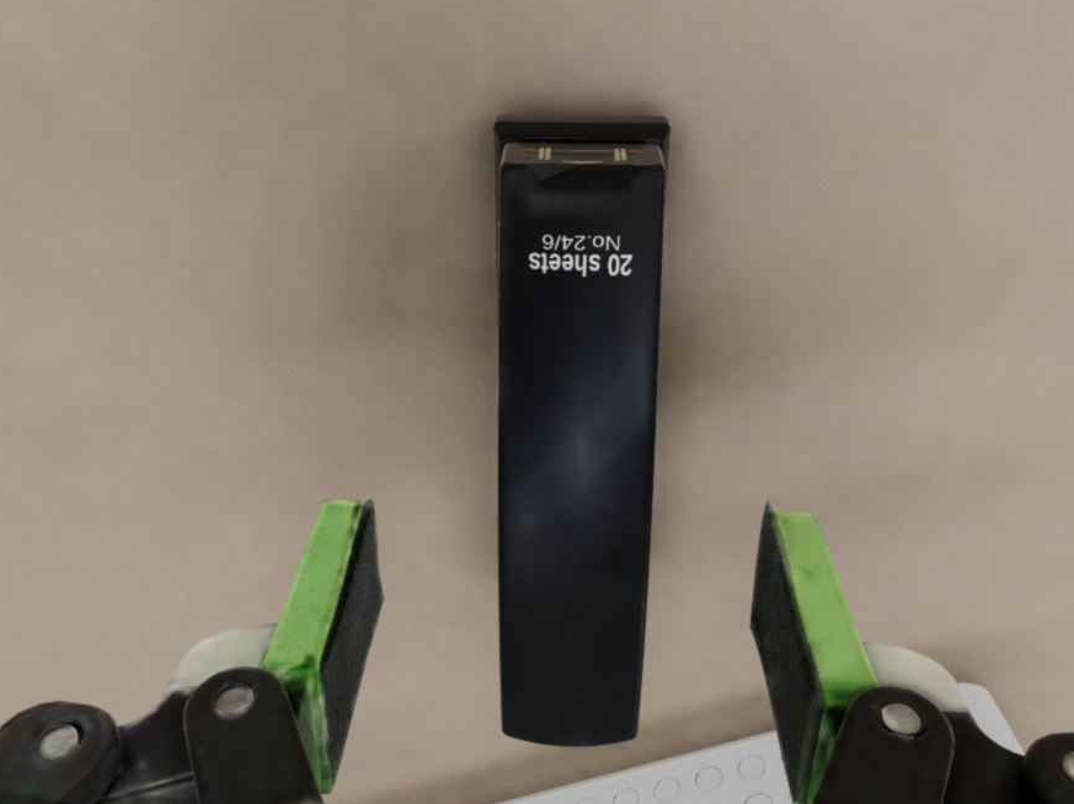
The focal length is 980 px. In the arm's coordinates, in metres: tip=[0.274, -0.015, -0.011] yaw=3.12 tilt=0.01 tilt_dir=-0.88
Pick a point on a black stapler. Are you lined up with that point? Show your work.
Black stapler: pixel (554, 547)
Going straight down, the gripper lands at: (566, 488)
Error right in the picture ≈ -0.003 m
Error up in the picture ≈ -0.011 m
Picture right, in the arm's axes = (cos(yaw), sin(yaw)) = (cos(3.12), sin(3.12)) = (-1.000, 0.022)
Picture up, in the arm's axes = (-sin(yaw), cos(yaw)) = (-0.022, -1.000)
Move = error right × picture right + error up × picture up = -0.003 × (-1.000, 0.022) + (-0.011) × (-0.022, -1.000) = (0.003, 0.011) m
Target = tip + move = (0.274, -0.015) + (0.003, 0.011) = (0.277, -0.004) m
Length of the move = √(0.003² + 0.011²) = 0.011 m
Lined up (within 0.02 m)? 0.011 < 0.02, so yes
